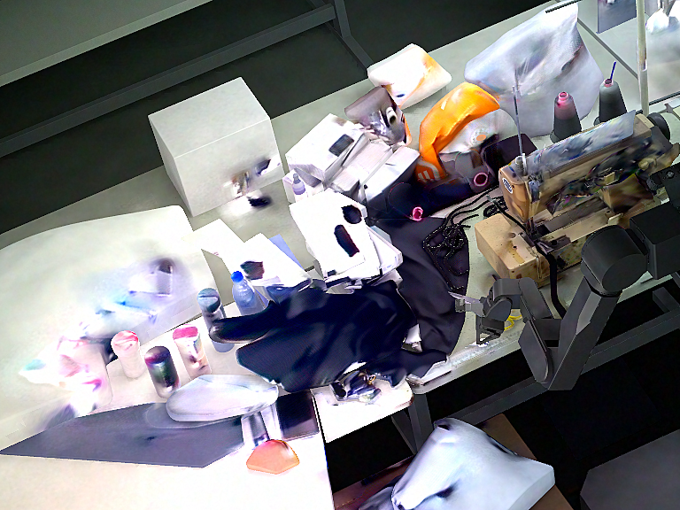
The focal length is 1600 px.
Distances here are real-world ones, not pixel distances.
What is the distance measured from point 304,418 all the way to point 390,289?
1.441 ft

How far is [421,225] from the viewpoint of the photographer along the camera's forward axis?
4635 millimetres

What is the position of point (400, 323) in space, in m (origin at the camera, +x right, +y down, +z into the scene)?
(0.162, 0.183, 4.283)

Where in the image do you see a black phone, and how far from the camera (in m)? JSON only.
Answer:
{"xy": [301, 421], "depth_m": 4.184}

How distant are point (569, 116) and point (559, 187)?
377 mm

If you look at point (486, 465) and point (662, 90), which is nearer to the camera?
point (486, 465)

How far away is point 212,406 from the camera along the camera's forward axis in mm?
4233

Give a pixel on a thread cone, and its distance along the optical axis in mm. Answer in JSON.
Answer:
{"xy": [563, 110], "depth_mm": 4494}

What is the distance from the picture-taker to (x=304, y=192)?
4672 mm

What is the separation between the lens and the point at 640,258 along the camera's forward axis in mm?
3681

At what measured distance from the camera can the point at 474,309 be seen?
417.8 cm

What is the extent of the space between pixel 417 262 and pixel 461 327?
10.82 inches

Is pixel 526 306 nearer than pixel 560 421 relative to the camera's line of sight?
Yes

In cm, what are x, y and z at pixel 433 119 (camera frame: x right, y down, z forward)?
(27.3, -39.7, 468.8)

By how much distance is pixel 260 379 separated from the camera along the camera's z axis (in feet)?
14.02

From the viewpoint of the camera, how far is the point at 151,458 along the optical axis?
418.2cm

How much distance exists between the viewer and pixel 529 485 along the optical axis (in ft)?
13.55

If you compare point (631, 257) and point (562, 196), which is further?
point (562, 196)

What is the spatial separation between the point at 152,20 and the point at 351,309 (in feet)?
5.83
